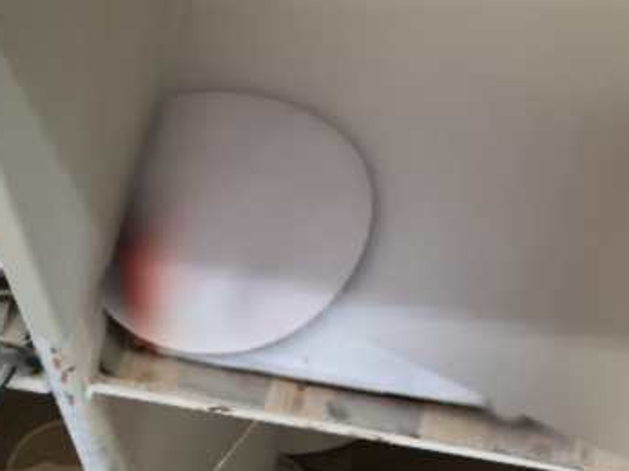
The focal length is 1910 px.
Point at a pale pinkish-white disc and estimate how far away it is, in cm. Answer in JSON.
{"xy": [270, 216], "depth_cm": 92.5}
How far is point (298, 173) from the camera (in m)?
0.935
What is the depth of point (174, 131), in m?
0.948
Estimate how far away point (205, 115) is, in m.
0.953
